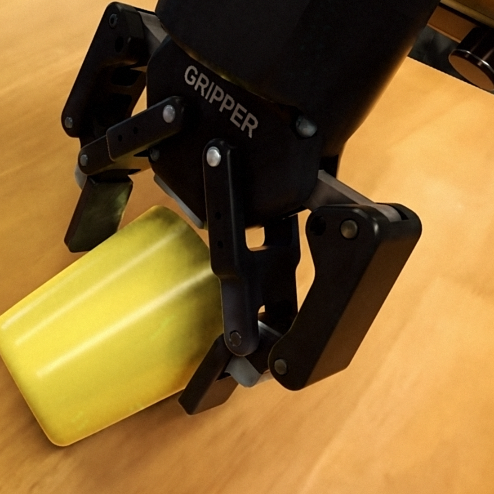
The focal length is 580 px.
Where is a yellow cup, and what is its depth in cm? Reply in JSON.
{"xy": [140, 306], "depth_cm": 21.2}
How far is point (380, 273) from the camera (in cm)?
15.9
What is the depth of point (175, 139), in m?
0.199
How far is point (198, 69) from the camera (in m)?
0.189
